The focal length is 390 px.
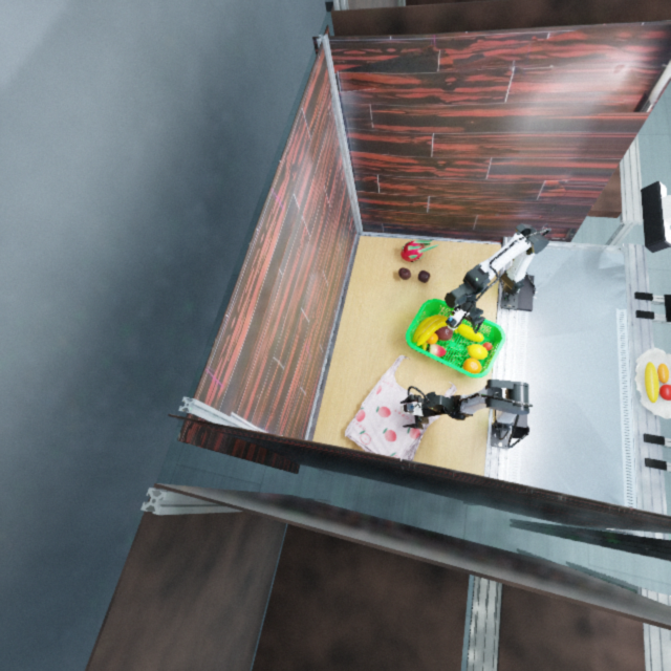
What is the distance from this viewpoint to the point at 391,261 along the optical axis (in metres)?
1.963

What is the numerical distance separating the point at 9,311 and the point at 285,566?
145.5cm

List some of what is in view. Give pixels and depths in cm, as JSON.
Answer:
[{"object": "red dragon fruit", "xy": [412, 251], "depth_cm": 185.9}, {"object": "green plastic basket", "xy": [497, 331], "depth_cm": 163.9}, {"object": "off-white wavy-edged container", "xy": [663, 405], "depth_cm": 149.2}]

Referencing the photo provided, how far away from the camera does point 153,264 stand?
2215mm

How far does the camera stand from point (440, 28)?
50.21 inches

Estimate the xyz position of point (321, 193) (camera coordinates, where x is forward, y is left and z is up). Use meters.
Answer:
(1.414, 0.052, 0.520)

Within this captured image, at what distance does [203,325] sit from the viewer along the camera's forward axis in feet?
9.130

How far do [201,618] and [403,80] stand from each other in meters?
1.730

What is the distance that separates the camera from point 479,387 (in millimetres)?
1641

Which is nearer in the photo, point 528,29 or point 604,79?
point 528,29

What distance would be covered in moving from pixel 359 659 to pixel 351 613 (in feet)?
0.440

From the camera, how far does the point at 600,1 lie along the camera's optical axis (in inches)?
44.15

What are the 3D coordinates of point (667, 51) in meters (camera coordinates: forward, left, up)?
(1.080, -0.927, 0.792)

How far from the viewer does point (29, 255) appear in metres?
1.544

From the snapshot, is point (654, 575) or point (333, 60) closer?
point (333, 60)

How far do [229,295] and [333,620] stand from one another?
2231mm

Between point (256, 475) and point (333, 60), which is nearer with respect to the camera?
point (333, 60)

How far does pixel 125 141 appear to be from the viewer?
191.4cm
